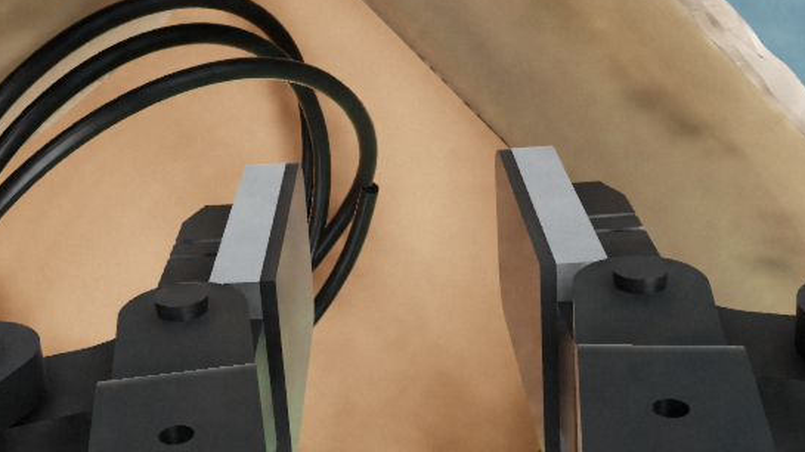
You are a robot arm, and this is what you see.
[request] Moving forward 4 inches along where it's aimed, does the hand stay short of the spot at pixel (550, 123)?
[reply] no
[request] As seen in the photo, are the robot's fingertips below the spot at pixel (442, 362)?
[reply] no
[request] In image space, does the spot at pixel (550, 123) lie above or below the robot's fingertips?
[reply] above
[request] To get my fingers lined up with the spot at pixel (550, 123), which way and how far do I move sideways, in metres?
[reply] 0.029 metres right
